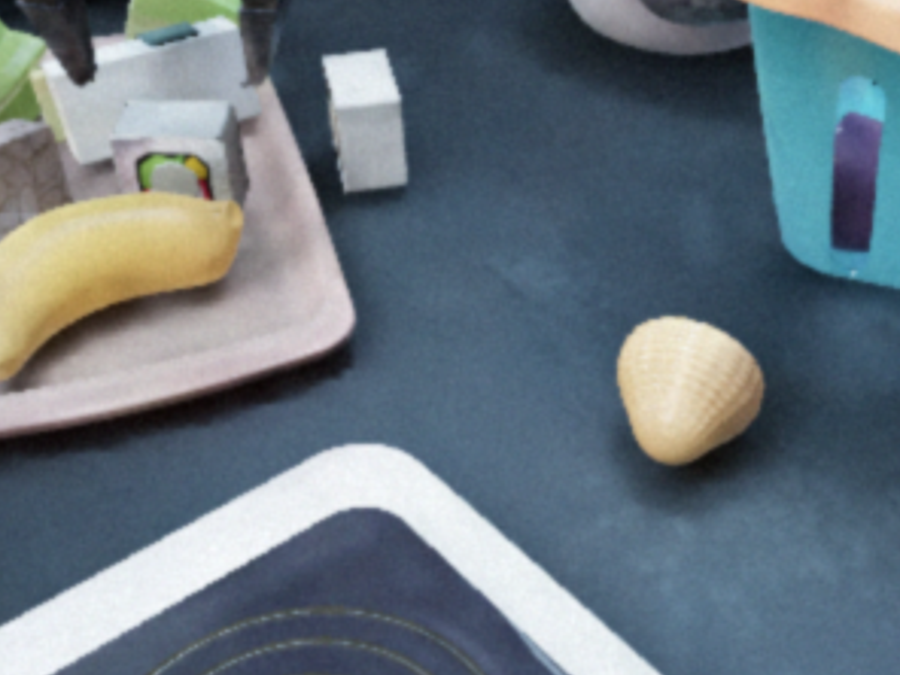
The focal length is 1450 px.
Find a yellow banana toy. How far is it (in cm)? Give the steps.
Pixel: (159, 247)
Edge pixels: (62, 207), (108, 303)
Size in the image = √((108 - 62)² + (303 - 207)²) = 106 px
Actual size ≈ 3.2 cm
Distance = focal length × actual size / size in the image = 1450 × 3.2 / 106 = 43.8 cm
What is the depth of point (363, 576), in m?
0.337
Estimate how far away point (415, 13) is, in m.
0.620
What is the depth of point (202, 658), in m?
0.319
